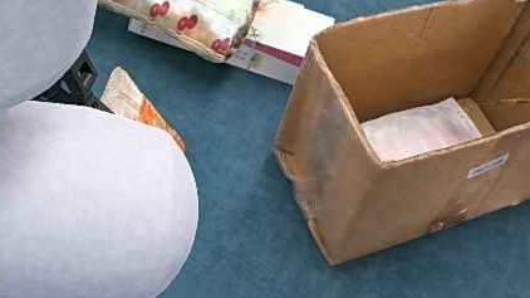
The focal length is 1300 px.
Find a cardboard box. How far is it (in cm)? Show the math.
Position in the image: (510, 101)
Edge pixels: (403, 7), (474, 217)
Apparent span = √((474 - 403)² + (217 - 7)²) = 222 px
Physical span ≈ 20.4 cm
Depth = focal length × physical span / apparent span = 1300 × 20.4 / 222 = 119.5 cm
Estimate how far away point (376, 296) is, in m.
1.118
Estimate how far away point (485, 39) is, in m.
1.198
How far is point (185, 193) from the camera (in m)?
0.680
